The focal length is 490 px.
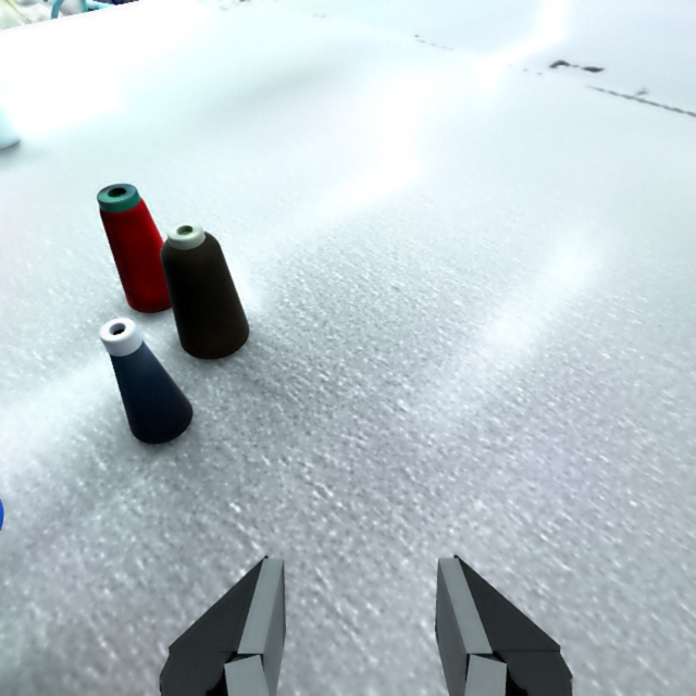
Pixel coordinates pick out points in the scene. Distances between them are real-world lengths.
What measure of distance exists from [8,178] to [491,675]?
2.263 ft

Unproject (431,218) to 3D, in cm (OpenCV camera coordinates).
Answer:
(8.8, -13.7, 51.2)

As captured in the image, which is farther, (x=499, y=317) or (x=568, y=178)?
(x=568, y=178)

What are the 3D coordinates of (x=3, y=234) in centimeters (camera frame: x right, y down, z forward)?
(-35.1, -11.6, 49.6)

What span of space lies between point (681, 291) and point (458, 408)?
25.1 centimetres

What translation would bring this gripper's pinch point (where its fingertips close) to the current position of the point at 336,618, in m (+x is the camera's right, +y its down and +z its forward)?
(-0.010, 0.067, 0.106)

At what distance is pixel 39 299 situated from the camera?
0.429 metres

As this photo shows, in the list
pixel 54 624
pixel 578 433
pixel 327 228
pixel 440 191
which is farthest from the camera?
pixel 440 191

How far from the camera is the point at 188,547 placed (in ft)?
0.928

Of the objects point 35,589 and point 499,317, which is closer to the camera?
point 35,589

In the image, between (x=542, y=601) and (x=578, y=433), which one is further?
(x=578, y=433)

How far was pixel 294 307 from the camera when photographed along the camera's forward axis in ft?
1.379

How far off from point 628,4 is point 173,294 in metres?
1.269

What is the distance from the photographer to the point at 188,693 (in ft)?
0.336

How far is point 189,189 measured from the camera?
21.77 inches

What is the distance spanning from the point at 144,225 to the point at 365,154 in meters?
0.333

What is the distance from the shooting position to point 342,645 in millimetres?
249

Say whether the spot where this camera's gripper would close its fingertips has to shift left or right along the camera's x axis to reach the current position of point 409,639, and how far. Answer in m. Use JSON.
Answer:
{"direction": "right", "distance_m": 0.028}

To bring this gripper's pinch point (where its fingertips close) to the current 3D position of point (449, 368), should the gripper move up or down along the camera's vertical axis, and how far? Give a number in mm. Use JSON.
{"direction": "up", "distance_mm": 61}

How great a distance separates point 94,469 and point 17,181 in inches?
17.01

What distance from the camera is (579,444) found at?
328mm

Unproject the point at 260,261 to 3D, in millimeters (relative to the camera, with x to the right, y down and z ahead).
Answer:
(-84, -83, 464)

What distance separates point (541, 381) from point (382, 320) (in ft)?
0.438

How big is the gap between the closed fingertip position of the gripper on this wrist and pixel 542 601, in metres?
0.162

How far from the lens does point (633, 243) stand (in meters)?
0.481

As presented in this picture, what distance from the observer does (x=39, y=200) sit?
53.9 centimetres

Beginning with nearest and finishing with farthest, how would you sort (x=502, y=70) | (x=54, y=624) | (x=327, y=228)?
(x=54, y=624), (x=327, y=228), (x=502, y=70)
